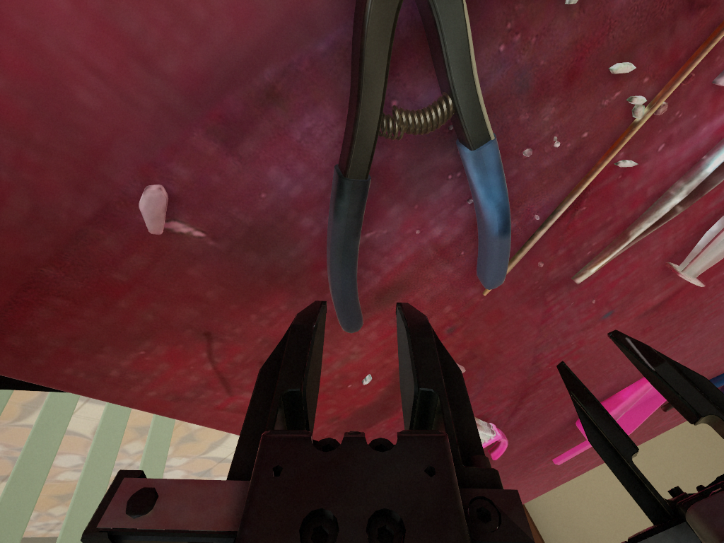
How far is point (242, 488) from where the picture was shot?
0.068 meters

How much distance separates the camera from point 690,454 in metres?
1.428

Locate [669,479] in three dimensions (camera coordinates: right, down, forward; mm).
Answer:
(1237, 834, 1438)

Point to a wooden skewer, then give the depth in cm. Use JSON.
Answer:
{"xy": [586, 181], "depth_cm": 16.8}

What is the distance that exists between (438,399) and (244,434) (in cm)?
5.1

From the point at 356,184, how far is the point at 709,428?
2.010 metres

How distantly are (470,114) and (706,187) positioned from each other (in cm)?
16.2

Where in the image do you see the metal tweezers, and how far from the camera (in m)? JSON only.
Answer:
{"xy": [655, 216], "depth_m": 0.194}

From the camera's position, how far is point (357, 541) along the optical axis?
5.2 centimetres

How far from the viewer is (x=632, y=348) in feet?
0.612

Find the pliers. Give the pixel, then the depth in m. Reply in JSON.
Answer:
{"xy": [491, 193], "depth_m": 0.142}

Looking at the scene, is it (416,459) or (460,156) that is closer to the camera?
(416,459)

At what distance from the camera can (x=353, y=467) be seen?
0.061 meters

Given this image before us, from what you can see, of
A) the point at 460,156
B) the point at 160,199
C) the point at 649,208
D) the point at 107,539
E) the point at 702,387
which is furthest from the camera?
the point at 649,208

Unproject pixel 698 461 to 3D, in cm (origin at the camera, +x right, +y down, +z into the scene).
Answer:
(132.2, 74.6, 140.6)

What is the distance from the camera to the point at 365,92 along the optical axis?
0.106 metres

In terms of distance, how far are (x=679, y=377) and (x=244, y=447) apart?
0.194 meters

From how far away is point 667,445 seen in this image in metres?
1.484

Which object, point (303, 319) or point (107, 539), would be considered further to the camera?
point (303, 319)

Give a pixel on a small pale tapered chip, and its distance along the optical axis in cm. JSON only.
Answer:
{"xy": [150, 211], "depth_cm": 12.2}

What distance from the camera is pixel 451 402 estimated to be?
9.9 cm
